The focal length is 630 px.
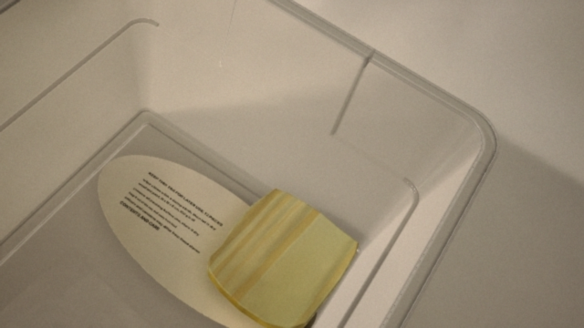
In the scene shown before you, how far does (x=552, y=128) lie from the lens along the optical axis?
0.43 metres

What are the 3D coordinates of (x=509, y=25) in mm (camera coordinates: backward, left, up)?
(-473, -163, 103)

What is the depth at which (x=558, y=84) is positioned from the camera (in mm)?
449

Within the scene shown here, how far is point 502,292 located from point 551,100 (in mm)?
157

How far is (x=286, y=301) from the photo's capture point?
314 mm

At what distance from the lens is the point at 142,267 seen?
0.32m

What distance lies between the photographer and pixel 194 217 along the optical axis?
33.9cm

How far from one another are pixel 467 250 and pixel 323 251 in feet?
0.30

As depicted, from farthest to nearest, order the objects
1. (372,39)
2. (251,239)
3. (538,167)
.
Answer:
(372,39) > (538,167) > (251,239)

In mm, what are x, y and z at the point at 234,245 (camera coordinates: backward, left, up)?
(-325, 30, -42)

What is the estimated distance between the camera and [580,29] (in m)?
0.48

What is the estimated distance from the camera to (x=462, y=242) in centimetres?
36.7

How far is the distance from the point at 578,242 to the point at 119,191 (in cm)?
26.9

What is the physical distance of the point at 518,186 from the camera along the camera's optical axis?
395 millimetres

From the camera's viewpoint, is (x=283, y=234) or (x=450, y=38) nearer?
(x=283, y=234)

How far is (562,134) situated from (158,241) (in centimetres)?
27.5

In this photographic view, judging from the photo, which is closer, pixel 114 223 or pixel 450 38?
pixel 114 223
